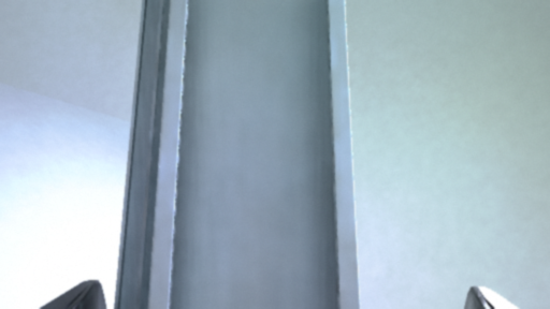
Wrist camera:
* **pixel <489, 298> range from camera:** 0.1 metres.
* **pixel <12, 239> z-depth:** 1.7 metres.
* **camera range to pixel <64, 245>:** 1.8 metres.
* **direct distance pixel <12, 239>–pixel <64, 245>:** 0.2 metres.
* **pixel <8, 279> camera distance:** 1.6 metres.
